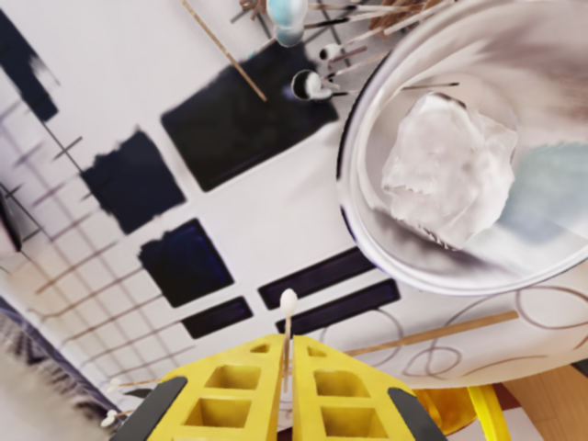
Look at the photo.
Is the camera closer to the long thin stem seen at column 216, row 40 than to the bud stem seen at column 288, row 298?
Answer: No
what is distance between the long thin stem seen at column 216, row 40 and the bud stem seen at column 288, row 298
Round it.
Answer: Roughly 4 inches
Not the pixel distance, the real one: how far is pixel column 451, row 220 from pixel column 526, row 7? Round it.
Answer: Roughly 2 inches
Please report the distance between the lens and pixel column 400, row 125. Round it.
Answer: Roughly 3 inches
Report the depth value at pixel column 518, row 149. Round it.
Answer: Roughly 4 inches
